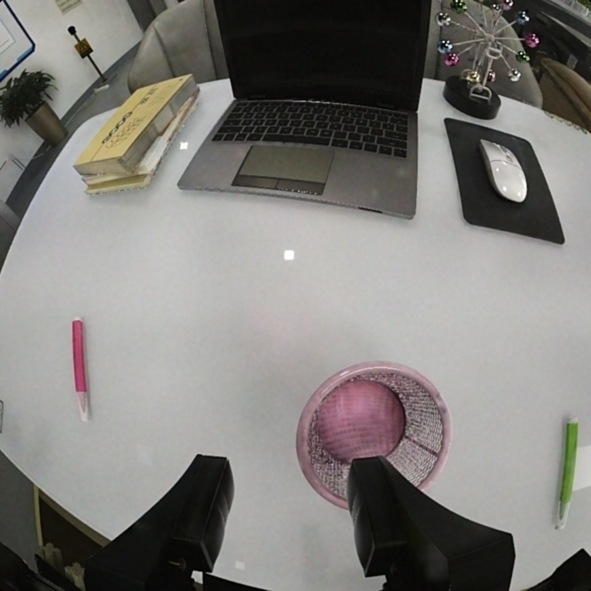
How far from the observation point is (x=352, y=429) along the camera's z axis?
22.1cm

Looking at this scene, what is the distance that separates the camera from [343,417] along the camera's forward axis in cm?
22.5

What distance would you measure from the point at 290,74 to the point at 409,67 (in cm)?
17.2

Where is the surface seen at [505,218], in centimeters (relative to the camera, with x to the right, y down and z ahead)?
(24.7, -9.1, 26.6)

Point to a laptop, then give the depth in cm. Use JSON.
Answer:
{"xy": [347, 131], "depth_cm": 32.6}

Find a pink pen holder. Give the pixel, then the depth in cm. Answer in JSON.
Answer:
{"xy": [335, 425], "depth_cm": 22.4}

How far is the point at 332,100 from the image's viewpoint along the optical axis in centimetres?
35.4

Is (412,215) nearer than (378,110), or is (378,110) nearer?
(412,215)

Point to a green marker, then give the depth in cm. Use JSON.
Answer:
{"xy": [573, 442], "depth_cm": 16.5}

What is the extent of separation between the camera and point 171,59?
1.851ft

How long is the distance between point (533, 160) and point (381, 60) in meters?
0.266

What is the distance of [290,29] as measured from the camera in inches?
10.71

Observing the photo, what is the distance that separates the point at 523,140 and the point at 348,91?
291 mm

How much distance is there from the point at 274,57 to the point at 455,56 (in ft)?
0.908

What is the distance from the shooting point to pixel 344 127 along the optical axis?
329mm

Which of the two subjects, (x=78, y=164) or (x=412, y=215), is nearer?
(x=412, y=215)

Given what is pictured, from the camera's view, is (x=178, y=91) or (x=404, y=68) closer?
(x=404, y=68)

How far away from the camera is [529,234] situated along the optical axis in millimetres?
255

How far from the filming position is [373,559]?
5.3 centimetres

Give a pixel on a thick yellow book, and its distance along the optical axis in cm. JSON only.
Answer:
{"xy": [138, 123], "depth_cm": 32.4}

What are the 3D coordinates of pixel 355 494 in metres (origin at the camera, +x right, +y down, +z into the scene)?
(0.020, 0.066, 0.078)
